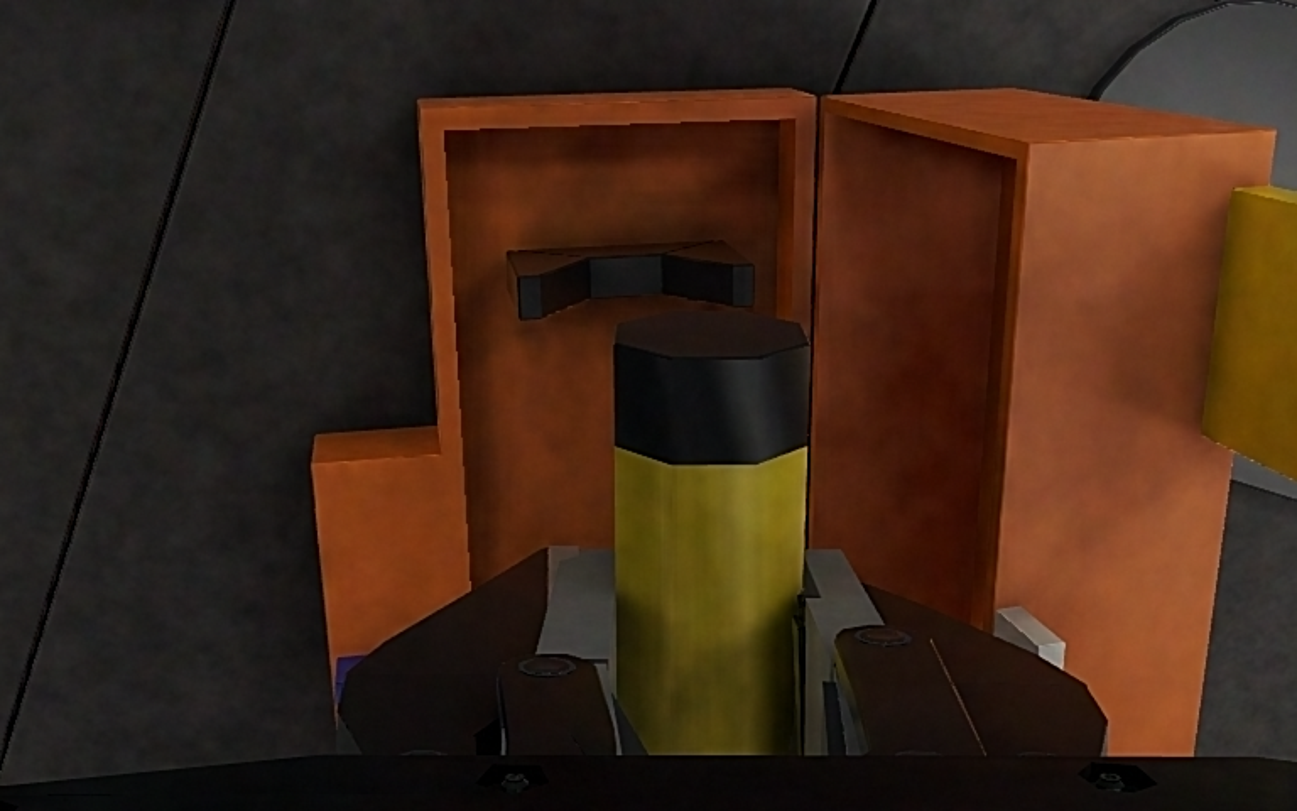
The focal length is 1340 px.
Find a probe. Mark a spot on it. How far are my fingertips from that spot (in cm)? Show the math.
Where the fingertips would meet: at (701, 673), depth: about 14.5 cm
Probe: at (740, 389), depth: about 11.7 cm
Ahead = object depth - fingertip depth = 11.7 - 14.5 = -2.8 cm
Right of the fingertips: about 0.2 cm
Down from the fingertips: about -3.0 cm
Straight-line distance = sqrt(ahead^2 + right^2 + down^2) = sqrt((-2.8)^2 + 0.2^2 + (-3.0)^2) = 4.1 cm
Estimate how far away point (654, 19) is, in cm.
18.9
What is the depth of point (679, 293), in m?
0.19
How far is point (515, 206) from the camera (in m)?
0.19
